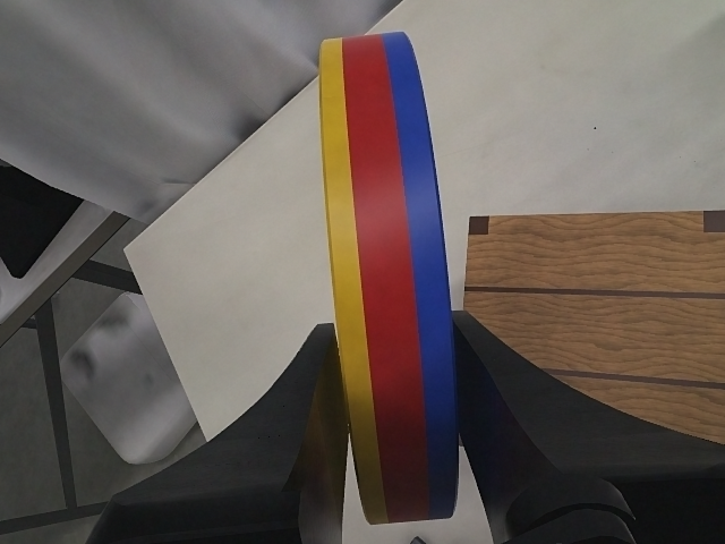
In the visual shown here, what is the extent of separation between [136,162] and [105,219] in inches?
4.84

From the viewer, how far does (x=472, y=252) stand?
329 mm

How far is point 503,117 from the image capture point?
44.5cm

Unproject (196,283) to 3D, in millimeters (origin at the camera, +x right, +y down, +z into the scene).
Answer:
(-159, 11, 529)

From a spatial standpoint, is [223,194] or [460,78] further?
[223,194]

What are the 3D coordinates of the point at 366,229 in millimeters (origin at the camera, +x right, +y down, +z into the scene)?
(1, -7, 95)

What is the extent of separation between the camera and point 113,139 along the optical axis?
1.539 ft

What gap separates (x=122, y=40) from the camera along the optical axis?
0.404 m

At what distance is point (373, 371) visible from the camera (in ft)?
0.317

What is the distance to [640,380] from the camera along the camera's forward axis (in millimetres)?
280

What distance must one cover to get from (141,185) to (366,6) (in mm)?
276

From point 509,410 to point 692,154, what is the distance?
1.266 feet

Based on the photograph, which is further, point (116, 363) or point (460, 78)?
point (116, 363)

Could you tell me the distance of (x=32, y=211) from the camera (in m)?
0.635

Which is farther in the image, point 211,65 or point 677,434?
point 211,65

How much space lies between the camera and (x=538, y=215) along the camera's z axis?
31.9 centimetres

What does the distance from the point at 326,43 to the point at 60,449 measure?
1.145 metres

